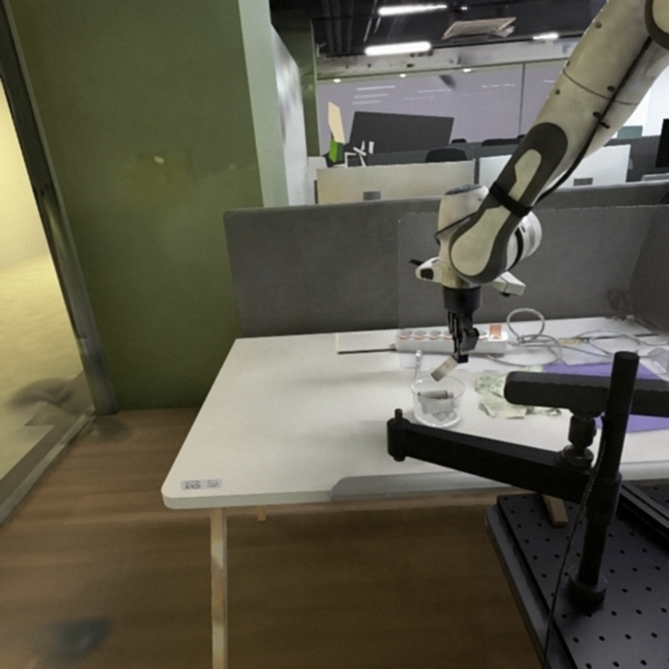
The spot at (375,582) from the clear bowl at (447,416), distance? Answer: The direct distance between the spot at (375,582) and the clear bowl at (447,416) works out to 0.80 m.
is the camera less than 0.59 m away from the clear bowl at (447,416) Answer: no
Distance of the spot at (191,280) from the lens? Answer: The distance between the lens and the spot at (191,280) is 2.37 m.
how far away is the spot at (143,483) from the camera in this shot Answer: The spot at (143,483) sits 2.06 m from the camera.
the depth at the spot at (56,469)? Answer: The spot at (56,469) is at a depth of 2.20 m.
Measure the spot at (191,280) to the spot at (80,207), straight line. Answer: Between the spot at (191,280) and the spot at (80,207), the distance is 0.59 m.
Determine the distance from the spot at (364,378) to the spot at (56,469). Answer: The spot at (56,469) lies at a distance from the spot at (364,378) of about 1.70 m.
